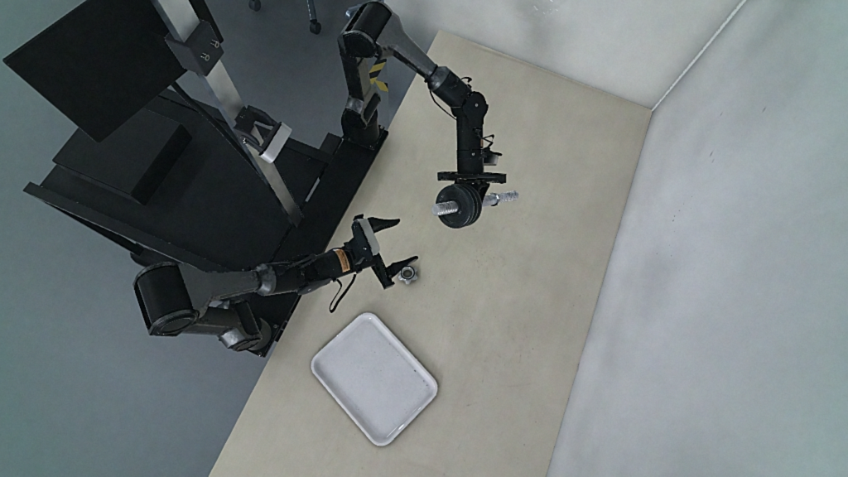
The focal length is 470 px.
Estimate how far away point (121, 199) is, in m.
1.240
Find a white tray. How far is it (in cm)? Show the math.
Pixel: (361, 358)
Edges: (336, 336), (412, 420)
Apparent span = sqrt((412 - 336)^2 + (420 - 336)^2) = 113 px
Actual span: about 26.5 cm
Distance = focal length * actual span / apparent span = 470 * 26.5 / 113 = 110.2 cm
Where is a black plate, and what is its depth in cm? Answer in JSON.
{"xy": [467, 204], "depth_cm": 96.8}
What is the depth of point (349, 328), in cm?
114.2
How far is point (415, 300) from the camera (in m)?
1.184
